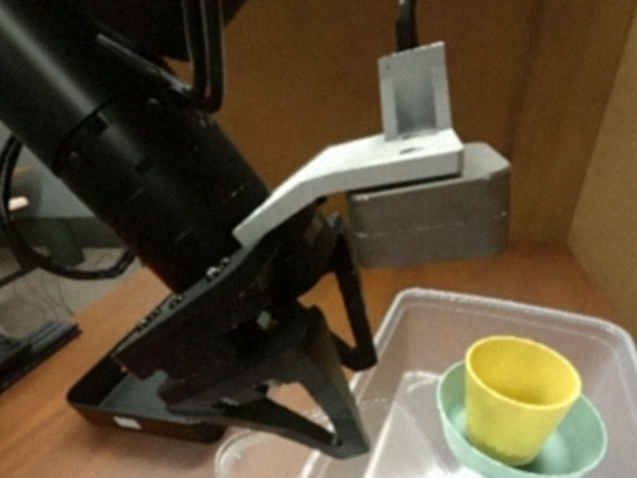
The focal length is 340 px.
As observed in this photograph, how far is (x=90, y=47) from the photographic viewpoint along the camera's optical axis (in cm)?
10.6

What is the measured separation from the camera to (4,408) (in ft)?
1.277

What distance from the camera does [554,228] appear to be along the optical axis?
63.0 centimetres

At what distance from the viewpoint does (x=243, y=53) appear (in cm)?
68.4

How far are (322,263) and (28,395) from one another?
1.650 ft

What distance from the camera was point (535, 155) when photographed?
60.1 centimetres

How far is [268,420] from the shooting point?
126 mm

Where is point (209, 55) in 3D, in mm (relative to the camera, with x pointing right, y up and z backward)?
(-24, 38, -80)

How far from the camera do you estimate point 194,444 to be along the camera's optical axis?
31.9cm

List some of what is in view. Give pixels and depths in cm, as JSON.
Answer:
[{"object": "yellow cup", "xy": [509, 416], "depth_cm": 23.4}]

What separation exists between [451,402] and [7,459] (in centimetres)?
46.0

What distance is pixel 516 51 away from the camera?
1.851 ft

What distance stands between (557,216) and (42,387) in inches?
32.87

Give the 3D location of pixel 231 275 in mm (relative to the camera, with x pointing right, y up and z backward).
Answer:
(-23, -10, -88)

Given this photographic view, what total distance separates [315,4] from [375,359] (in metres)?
0.621

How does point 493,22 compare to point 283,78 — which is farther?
point 283,78

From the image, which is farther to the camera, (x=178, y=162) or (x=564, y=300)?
(x=564, y=300)

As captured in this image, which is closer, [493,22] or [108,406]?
[108,406]
